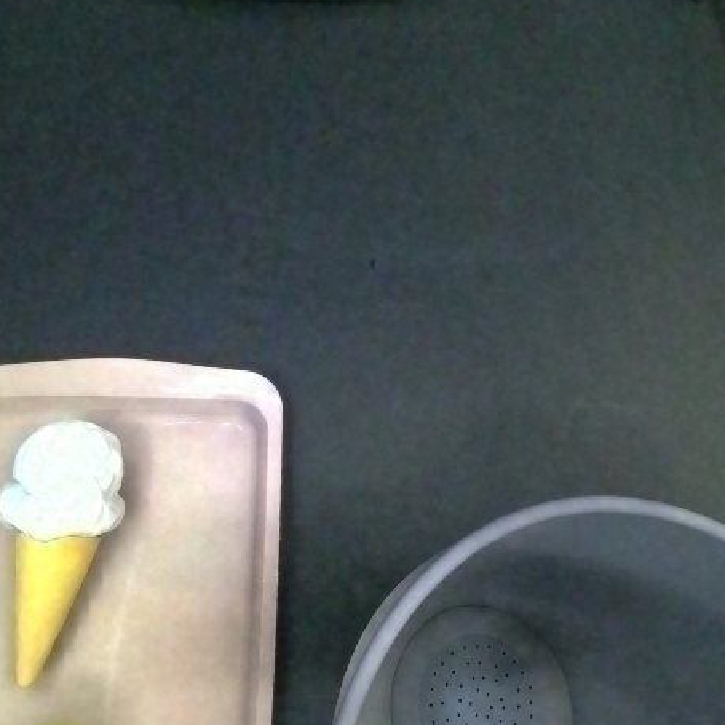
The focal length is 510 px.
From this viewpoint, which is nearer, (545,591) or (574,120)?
(545,591)

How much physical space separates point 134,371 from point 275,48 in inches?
8.80

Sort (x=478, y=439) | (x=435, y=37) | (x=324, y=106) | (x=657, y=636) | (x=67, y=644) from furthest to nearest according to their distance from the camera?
(x=435, y=37) → (x=324, y=106) → (x=478, y=439) → (x=67, y=644) → (x=657, y=636)

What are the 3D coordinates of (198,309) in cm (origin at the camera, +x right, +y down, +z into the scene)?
(-7.9, -2.5, 24.5)

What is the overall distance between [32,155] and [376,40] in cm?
21.2

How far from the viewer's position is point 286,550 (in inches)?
8.05

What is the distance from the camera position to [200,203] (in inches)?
10.58

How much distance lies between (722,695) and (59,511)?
212mm

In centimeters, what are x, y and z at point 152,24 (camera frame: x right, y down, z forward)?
(-12.8, -20.5, 31.8)

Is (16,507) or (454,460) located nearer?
(16,507)

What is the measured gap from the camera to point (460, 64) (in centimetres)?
32.5

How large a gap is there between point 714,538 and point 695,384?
0.545 feet

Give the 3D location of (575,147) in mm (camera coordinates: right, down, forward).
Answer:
(124, -124, 305)

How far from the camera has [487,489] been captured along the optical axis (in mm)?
221

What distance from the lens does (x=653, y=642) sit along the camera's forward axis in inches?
6.25

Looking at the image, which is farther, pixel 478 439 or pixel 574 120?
pixel 574 120

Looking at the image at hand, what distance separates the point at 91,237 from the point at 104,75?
112mm

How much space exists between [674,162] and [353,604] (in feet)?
0.996

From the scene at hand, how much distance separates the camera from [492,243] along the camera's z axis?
273 mm

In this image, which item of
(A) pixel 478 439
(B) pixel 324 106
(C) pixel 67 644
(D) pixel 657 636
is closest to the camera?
(D) pixel 657 636

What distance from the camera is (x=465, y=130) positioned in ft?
0.996

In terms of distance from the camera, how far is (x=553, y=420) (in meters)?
0.236

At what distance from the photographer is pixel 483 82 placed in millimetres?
320
